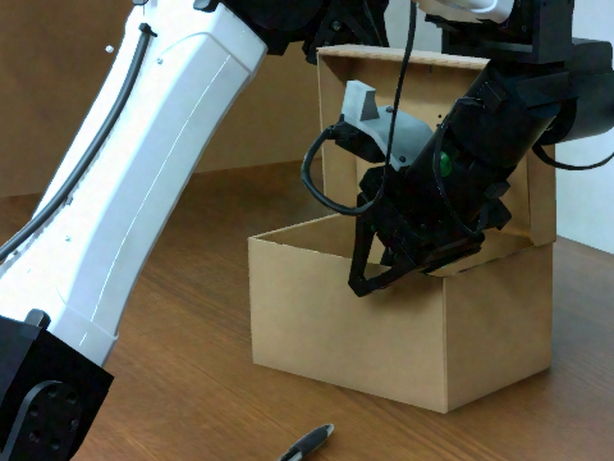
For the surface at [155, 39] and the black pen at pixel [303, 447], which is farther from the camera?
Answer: the black pen at pixel [303, 447]
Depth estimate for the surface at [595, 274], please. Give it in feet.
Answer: 5.3 ft
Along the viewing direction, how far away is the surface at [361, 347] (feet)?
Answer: 4.3 ft
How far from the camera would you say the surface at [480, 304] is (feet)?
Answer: 4.2 ft
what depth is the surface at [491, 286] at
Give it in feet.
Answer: 4.2 ft
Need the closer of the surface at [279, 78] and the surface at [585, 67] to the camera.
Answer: the surface at [585, 67]
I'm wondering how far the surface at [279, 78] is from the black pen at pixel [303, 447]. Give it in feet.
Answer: 3.3 ft
